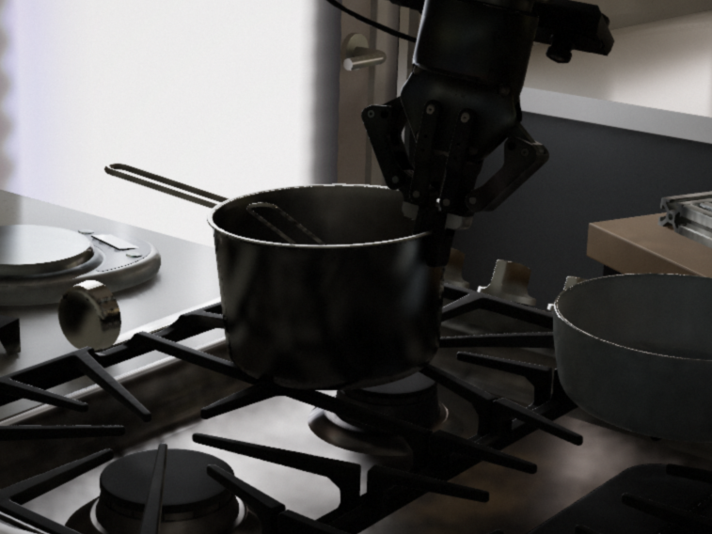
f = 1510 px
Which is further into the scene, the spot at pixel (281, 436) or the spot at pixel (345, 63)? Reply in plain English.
Between the spot at pixel (281, 436) and the spot at pixel (345, 63), the greater distance from the camera belongs to the spot at pixel (345, 63).
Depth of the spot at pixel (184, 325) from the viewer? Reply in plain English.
The estimated depth of the spot at pixel (184, 325) from the camera is 1.16 metres.
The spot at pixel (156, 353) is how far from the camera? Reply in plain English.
The photo places the spot at pixel (156, 353) at a depth of 1.21 metres.
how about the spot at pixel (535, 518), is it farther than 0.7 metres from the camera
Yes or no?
yes
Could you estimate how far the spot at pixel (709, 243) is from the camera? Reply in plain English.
From where the picture was taken, the spot at pixel (709, 243) is about 1.62 metres away.
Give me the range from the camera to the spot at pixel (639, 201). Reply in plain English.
From where the picture was taken, the spot at pixel (639, 201) is about 2.32 metres away.
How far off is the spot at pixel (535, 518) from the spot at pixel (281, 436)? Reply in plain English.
The actual distance between the spot at pixel (281, 436) and the spot at pixel (535, 518) is close to 0.21 metres.
